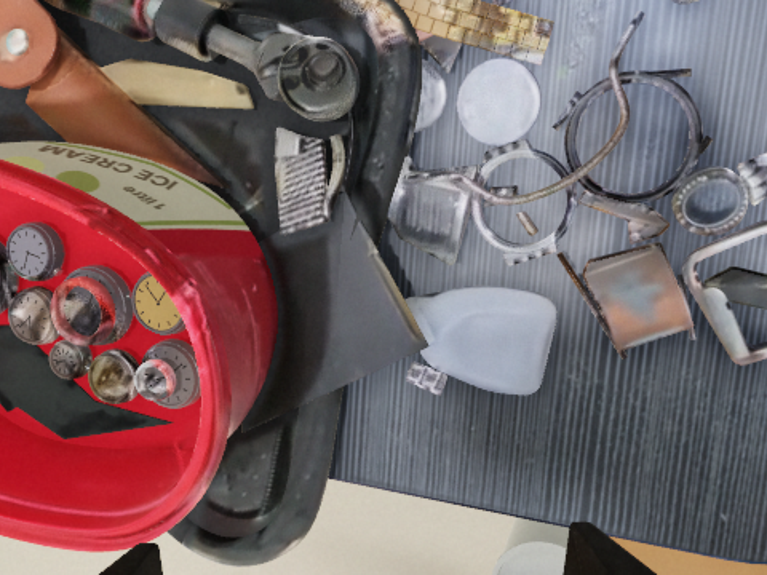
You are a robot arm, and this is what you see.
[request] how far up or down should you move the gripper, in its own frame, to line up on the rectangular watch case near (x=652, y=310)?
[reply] down: 1.8 cm
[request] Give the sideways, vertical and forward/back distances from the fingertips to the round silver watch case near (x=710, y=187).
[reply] right: 10.8 cm, up: 2.2 cm and forward: 13.5 cm
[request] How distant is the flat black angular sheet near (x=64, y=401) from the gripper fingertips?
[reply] about 22.8 cm
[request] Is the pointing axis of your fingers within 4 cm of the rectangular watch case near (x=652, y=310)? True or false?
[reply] false
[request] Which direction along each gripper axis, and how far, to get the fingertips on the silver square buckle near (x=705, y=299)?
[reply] right: 10.9 cm, down: 1.3 cm and forward: 12.5 cm
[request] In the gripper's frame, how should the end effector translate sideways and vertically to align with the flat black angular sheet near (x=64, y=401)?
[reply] left: 12.8 cm and down: 7.6 cm
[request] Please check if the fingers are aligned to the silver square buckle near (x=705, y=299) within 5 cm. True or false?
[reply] false
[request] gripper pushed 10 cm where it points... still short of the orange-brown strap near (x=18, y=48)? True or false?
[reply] true
